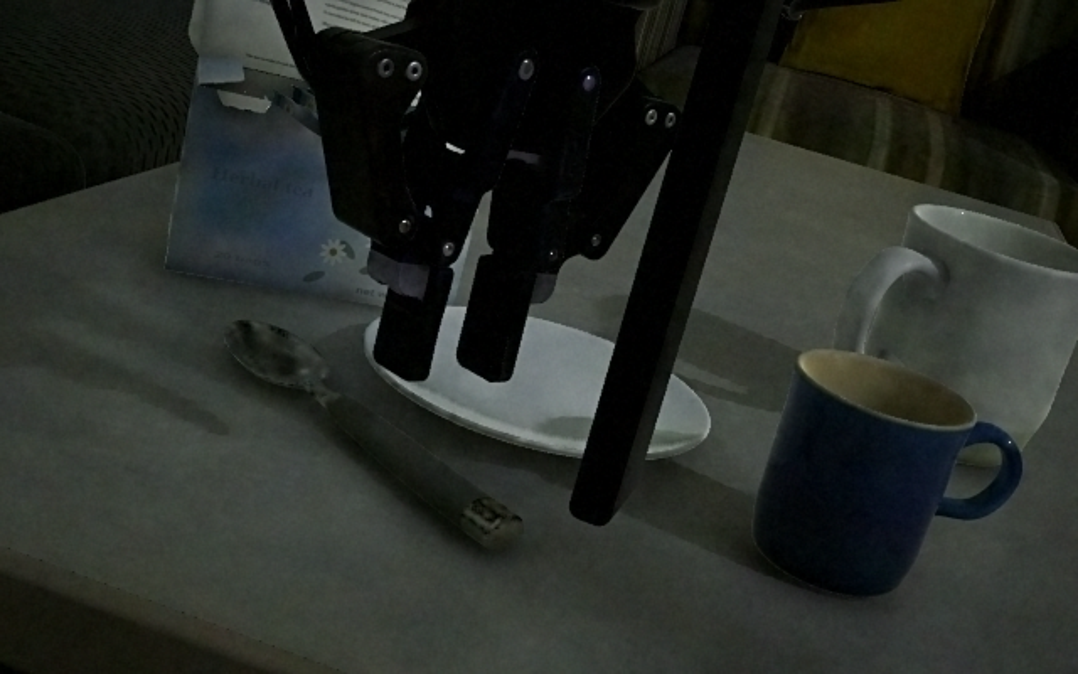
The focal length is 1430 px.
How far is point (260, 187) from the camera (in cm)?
60.7
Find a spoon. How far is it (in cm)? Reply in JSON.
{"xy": [246, 346], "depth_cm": 54.4}
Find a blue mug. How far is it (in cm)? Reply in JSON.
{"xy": [816, 523], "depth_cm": 46.8}
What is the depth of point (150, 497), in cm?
42.4
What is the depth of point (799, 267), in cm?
91.6
